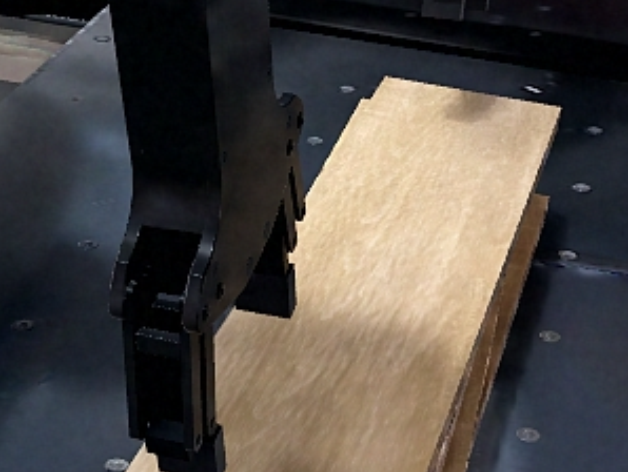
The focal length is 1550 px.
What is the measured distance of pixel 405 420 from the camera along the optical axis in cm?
52.7

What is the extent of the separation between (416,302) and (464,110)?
0.19 meters

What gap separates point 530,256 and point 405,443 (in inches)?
9.69

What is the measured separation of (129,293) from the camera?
376 mm

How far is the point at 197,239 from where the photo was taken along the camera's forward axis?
15.15 inches

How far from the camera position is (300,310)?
58.5 cm

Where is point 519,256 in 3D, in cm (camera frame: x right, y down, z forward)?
(9.7, 1.0, 74.2)

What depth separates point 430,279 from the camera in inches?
24.20

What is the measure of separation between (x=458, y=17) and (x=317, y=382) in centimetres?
22.9

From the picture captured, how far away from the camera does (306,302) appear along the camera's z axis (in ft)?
1.94

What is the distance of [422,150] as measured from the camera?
2.363ft

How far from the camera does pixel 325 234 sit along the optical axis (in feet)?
2.10

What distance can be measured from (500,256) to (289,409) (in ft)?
0.48

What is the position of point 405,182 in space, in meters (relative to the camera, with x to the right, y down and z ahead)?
(0.040, -0.024, 0.690)

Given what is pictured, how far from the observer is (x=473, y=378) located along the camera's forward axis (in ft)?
1.97

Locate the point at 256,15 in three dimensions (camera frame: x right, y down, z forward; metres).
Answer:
(-0.014, -0.054, 0.379)

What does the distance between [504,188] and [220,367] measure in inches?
7.84

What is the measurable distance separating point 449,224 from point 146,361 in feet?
0.92
